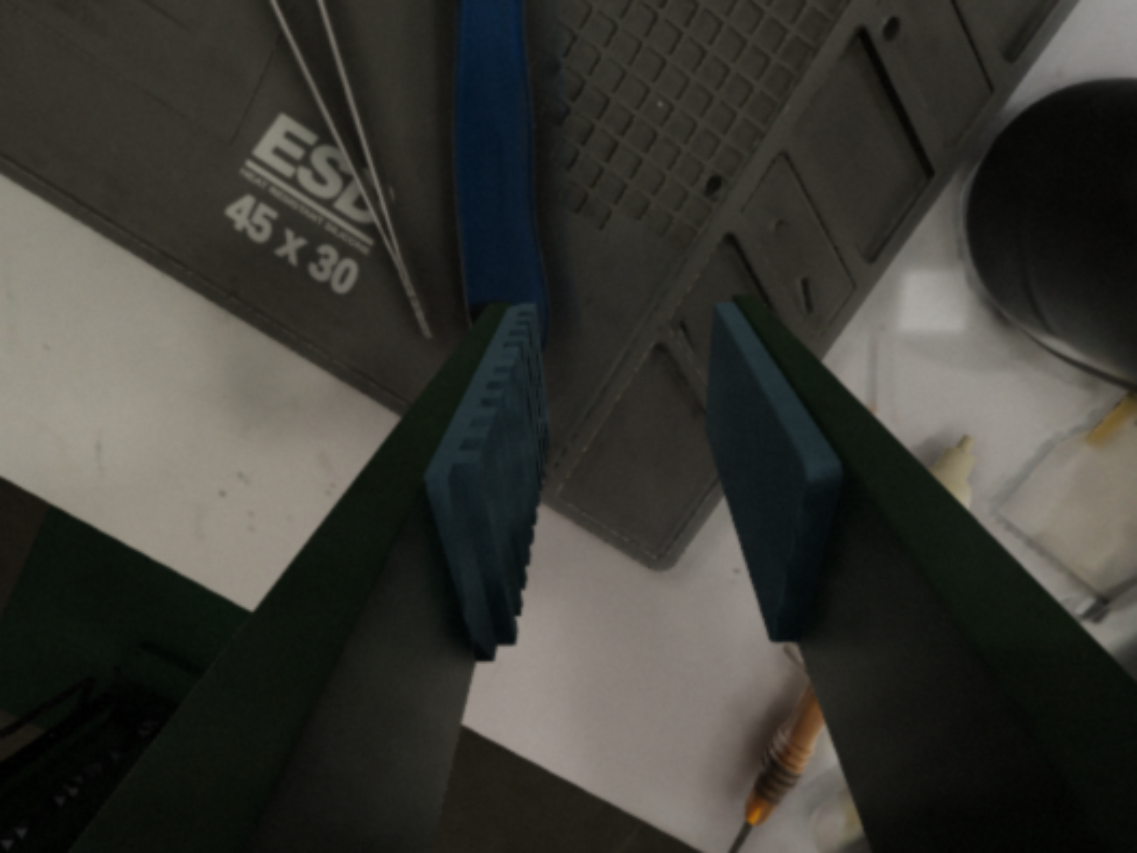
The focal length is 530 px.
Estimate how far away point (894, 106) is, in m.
0.14
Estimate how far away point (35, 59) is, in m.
0.14
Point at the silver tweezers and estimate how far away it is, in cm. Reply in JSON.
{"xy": [397, 242], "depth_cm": 14.7}
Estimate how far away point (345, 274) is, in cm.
15.5
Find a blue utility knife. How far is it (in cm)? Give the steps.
Pixel: (489, 186)
Opposite edges: (452, 99), (531, 94)
Span in pixels = sqrt((531 - 452)**2 + (99 - 94)**2) = 79 px
Real span ~ 2.0 cm
Distance from the camera = focal length * real span / span in pixels = 530 * 2.0 / 79 = 13.4 cm
